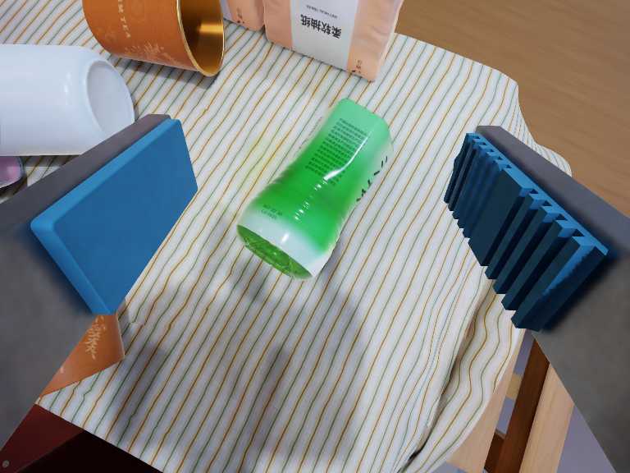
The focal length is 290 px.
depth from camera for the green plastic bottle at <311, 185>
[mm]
187mm
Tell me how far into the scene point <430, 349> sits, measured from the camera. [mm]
227mm
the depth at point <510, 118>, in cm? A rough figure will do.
27cm
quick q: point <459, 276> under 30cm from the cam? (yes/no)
yes
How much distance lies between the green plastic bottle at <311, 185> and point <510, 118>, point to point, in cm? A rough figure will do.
22cm
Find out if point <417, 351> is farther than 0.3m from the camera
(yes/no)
no
